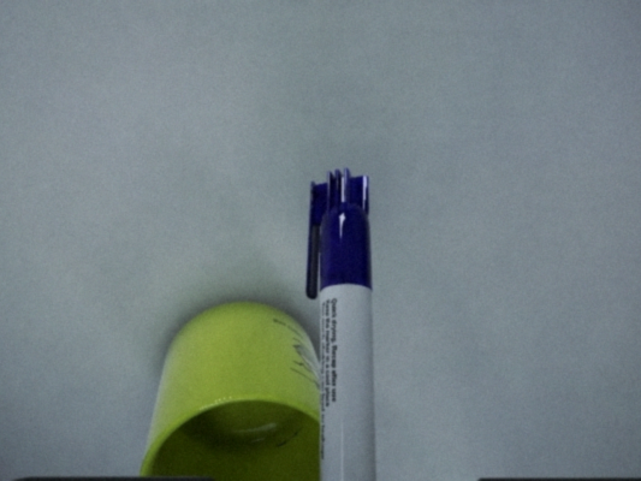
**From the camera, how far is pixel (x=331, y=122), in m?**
Approx. 0.293 m

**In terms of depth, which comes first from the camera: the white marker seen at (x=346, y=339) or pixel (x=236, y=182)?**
The white marker seen at (x=346, y=339)

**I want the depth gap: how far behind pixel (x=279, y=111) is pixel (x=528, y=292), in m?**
Approx. 0.053 m

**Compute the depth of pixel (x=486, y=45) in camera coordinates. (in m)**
Approx. 0.294 m

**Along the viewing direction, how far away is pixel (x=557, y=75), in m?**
Approx. 0.304 m

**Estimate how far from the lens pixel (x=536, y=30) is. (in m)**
Approx. 0.296 m

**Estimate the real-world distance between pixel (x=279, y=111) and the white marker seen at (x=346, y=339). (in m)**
Approx. 0.161 m

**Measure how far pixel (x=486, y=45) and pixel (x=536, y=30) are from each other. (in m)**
Approx. 0.028 m

